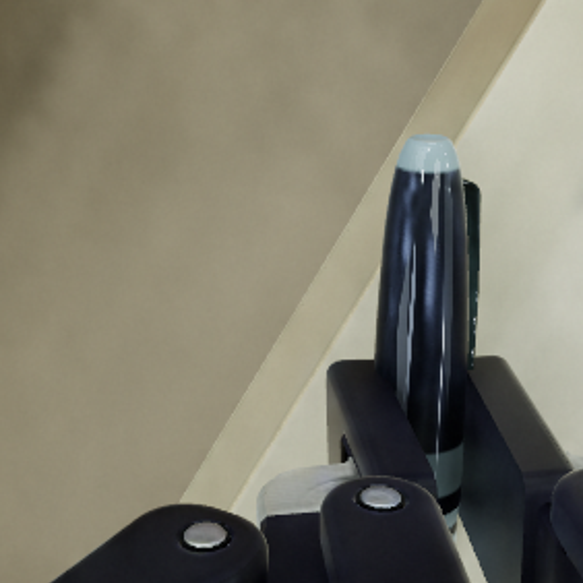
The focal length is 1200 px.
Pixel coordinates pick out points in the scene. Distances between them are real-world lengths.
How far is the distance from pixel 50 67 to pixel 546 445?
23.9 cm

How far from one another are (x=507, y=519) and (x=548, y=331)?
2.70 inches

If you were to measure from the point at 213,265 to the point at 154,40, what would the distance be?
0.070 meters

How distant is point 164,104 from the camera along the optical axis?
347 millimetres

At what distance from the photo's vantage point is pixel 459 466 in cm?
16.3

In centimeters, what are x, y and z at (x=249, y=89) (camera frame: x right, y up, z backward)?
(-1.2, 5.9, -34.7)

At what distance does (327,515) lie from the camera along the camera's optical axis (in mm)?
121

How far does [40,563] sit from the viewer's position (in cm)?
38.8

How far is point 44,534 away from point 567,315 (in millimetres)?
232

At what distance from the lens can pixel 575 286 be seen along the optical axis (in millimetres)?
203

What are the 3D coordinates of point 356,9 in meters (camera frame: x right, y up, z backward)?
(0.019, 0.082, -0.343)

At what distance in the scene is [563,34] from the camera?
190 mm

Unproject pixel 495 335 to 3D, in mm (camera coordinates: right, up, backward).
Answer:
(34, -7, -204)

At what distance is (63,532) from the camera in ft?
1.263

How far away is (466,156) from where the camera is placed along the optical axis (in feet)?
0.638

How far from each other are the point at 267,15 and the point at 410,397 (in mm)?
208

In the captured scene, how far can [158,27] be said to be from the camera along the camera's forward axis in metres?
0.340
